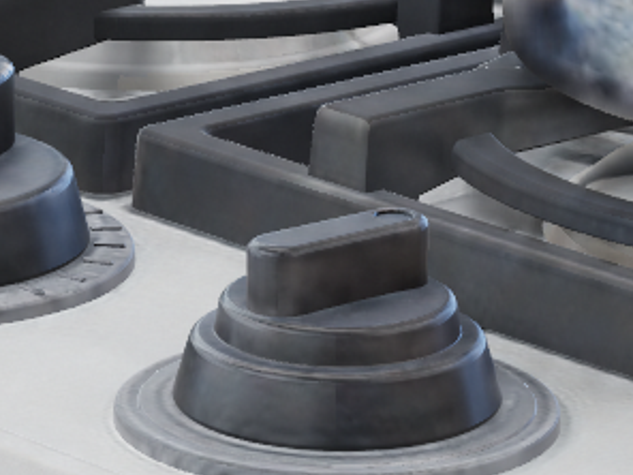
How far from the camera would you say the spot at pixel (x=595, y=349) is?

23.0 in

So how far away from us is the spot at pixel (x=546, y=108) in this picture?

24.7 in

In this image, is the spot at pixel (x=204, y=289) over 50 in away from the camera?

no

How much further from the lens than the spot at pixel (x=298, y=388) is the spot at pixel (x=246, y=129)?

3.9 in

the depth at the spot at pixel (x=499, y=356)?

23.1 in

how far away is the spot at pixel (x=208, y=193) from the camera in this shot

24.8 in

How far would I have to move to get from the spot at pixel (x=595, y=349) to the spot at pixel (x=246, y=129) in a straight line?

3.1 in

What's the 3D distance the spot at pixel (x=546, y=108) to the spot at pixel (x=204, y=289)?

2.0 in

